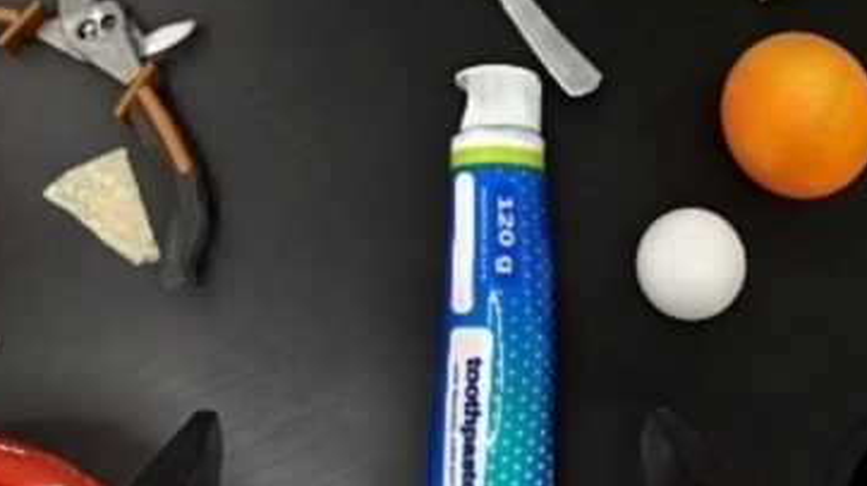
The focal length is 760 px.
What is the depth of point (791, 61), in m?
0.23
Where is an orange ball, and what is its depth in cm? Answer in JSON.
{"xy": [810, 135], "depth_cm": 22.6}
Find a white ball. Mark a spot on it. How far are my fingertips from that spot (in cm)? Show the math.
Where the fingertips would meet: at (435, 431), depth ≈ 15.1 cm
White ball: at (695, 250), depth ≈ 23.9 cm
Ahead = object depth − fingertip depth = 23.9 − 15.1 = 8.8 cm
Right of the fingertips ≈ 9.3 cm
Down from the fingertips ≈ -4.5 cm
Total distance = √(ahead² + right² + down²) = √(8.8² + 9.3² + (-4.5)²) = 13.6 cm
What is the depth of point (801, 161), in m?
0.23
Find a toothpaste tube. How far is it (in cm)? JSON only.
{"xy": [480, 436], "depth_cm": 25.0}
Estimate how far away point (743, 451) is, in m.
0.27
